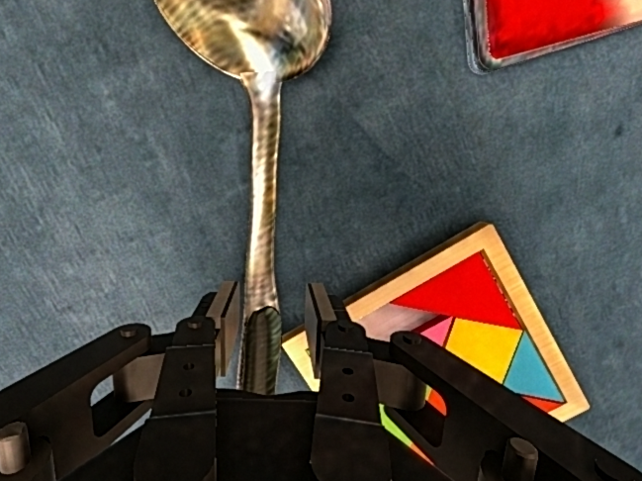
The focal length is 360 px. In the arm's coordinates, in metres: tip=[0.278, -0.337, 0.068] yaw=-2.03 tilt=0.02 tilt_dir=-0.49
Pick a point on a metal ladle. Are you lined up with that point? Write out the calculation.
Metal ladle: pixel (245, 1)
Spot straight below the gripper: (273, 285)
Offset right in the picture ≈ -0.014 m
Offset up in the picture ≈ 0.126 m
Picture right, in the arm's axes = (cos(yaw), sin(yaw)) = (cos(-2.03), sin(-2.03)) = (-0.443, -0.896)
Picture up, in the arm's axes = (-sin(yaw), cos(yaw)) = (0.896, -0.443)
Move = offset right * picture right + offset up * picture up = -0.014 * (-0.443, -0.896) + 0.126 * (0.896, -0.443) = (0.119, -0.043) m
Target = tip + move = (0.278, -0.337) + (0.119, -0.043) = (0.397, -0.380) m
Length of the move = sqrt(0.119^2 + (-0.043)^2) = 0.127 m
Lined up (within 0.02 m)? 0.127 >= 0.02, so no
